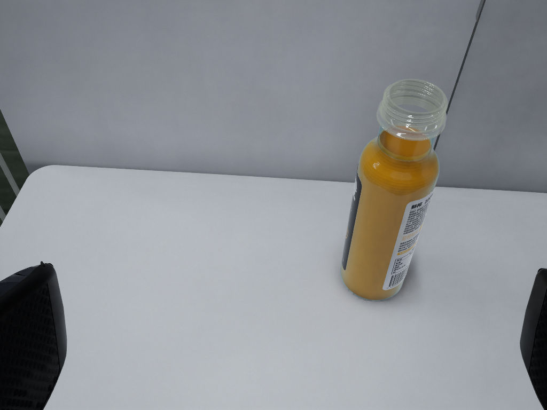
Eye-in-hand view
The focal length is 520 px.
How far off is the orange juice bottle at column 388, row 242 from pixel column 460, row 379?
0.117 m.
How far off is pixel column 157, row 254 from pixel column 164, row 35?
0.184 m.
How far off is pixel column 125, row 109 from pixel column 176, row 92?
0.054 m.
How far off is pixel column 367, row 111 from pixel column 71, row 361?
0.312 m.
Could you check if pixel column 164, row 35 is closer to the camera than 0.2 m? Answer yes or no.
No.
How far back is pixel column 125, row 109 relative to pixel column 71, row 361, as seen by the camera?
0.082 m.
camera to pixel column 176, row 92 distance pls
0.456 m.
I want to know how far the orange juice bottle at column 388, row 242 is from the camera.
0.371 m.
